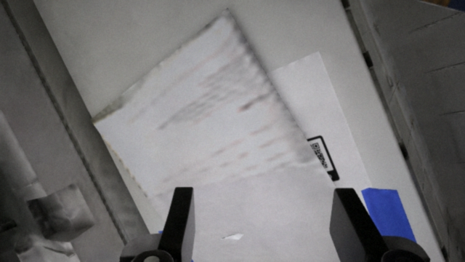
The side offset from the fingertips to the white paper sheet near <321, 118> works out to 5 centimetres to the right.
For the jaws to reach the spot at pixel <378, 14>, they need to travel 11 centimetres to the right, 6 centimetres up and 20 centimetres forward.
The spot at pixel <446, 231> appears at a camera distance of 33 centimetres.
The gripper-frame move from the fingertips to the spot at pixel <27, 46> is 22 centimetres to the left, 3 centimetres up and 24 centimetres forward.
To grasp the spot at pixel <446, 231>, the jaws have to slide right.
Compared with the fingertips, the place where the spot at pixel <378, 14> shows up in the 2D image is higher.
